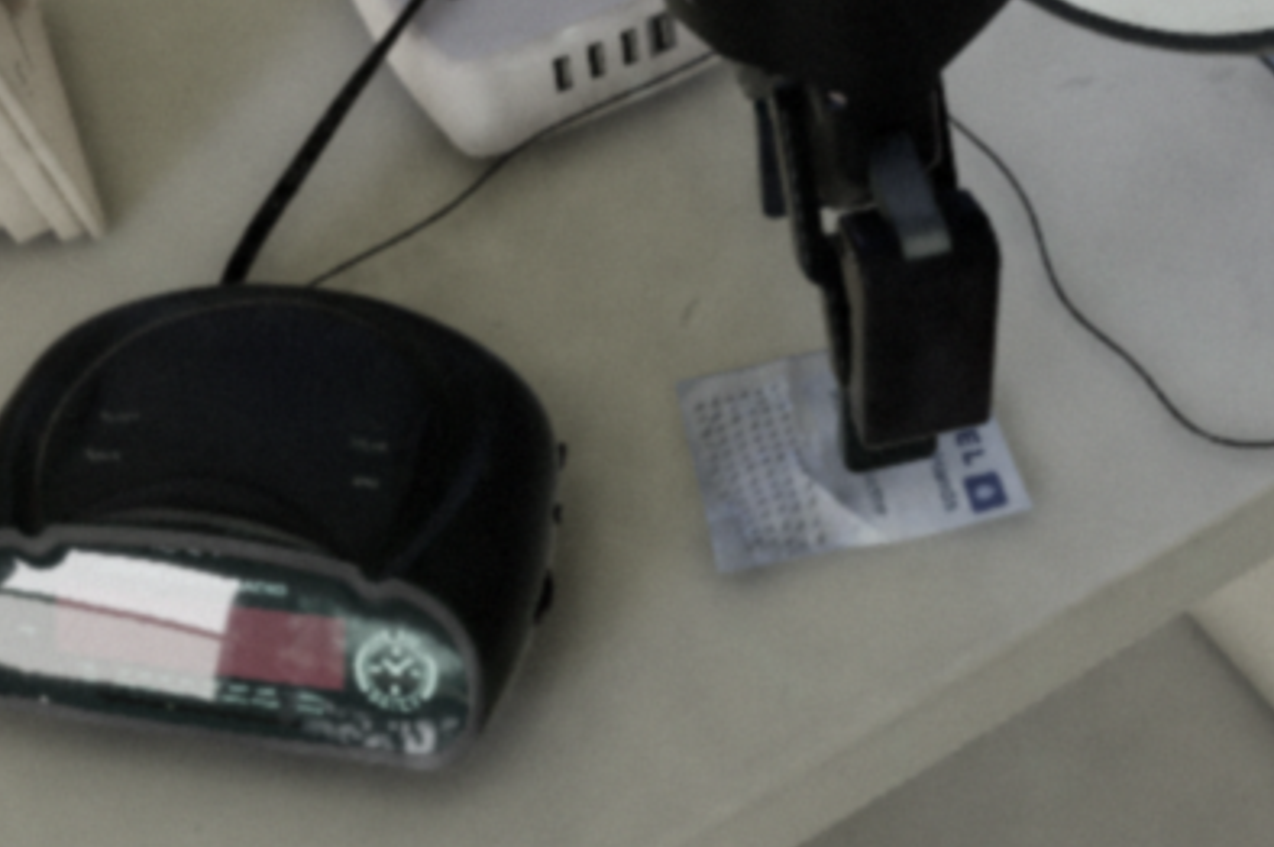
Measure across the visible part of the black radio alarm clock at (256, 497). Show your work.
Physical span ≈ 10.9 cm
Edge pixels: (222, 743), (287, 284)
Apparent span = sqrt((287 - 222)^2 + (743 - 284)^2) = 464 px
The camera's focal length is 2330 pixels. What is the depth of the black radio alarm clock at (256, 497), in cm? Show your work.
Depth = focal length * physical span / apparent span = 2330 * 10.9 / 464 = 54.7 cm
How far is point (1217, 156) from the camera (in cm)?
62.2
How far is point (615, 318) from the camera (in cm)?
60.3
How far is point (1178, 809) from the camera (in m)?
0.702
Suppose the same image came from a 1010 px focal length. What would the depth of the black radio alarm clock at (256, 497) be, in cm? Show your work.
Depth = focal length * physical span / apparent span = 1010 * 10.9 / 464 = 23.7 cm
